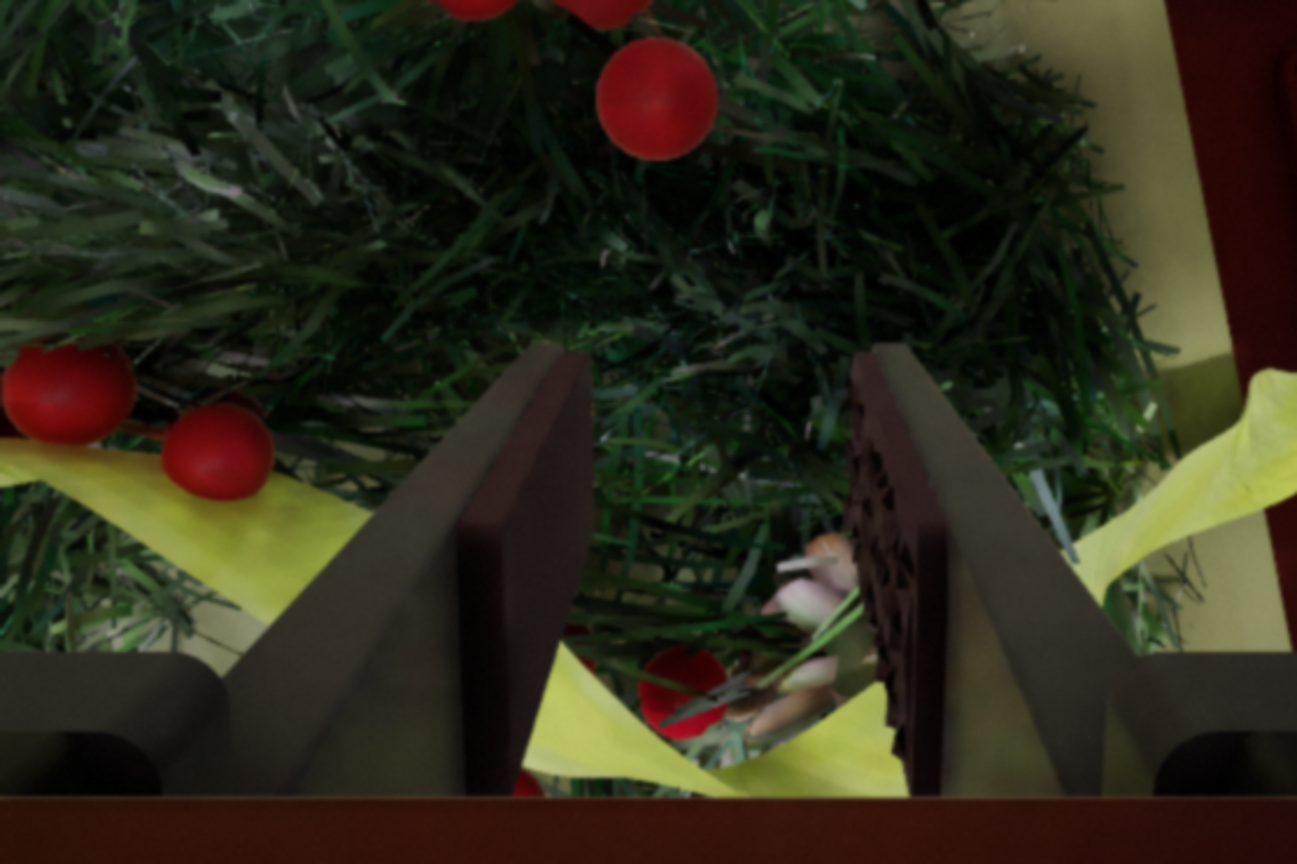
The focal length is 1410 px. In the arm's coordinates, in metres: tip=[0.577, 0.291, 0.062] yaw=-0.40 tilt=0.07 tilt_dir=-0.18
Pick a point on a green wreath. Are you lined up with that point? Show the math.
Green wreath: pixel (548, 78)
Where the gripper would land: (702, 362)
Error right in the picture: about -0.022 m
Error up in the picture: about 0.036 m
Picture right, in the arm's axes = (cos(yaw), sin(yaw)) = (cos(-0.40), sin(-0.40)) = (0.921, -0.389)
Picture up, in the arm's axes = (-sin(yaw), cos(yaw)) = (0.389, 0.921)
Move = error right * picture right + error up * picture up = -0.022 * (0.921, -0.389) + 0.036 * (0.389, 0.921) = (-0.006, 0.042) m
Target = tip + move = (0.577, 0.291) + (-0.006, 0.042) = (0.571, 0.333) m
Distance to move = sqrt((-0.006)^2 + 0.042^2) = 0.042 m
Lined up (within 0.02 m)? 0.042 >= 0.02, so no
